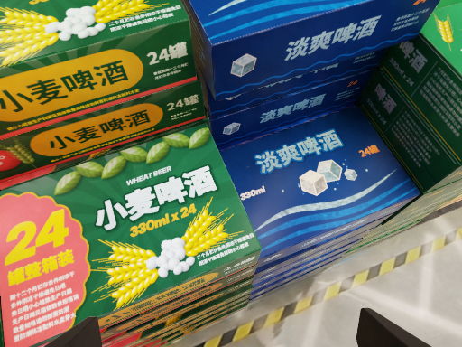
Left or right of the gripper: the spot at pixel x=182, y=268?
Left.

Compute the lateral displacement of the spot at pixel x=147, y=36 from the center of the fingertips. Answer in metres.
Should be 0.110 m to the left.

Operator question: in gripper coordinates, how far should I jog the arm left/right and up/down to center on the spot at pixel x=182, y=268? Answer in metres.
You'd move 0.076 m to the left and 0.222 m down.

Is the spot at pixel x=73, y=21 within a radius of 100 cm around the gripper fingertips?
yes

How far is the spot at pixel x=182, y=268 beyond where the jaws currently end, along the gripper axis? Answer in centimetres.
Estimated 34.4 cm.

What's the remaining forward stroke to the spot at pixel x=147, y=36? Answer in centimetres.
Close to 37.2 cm.

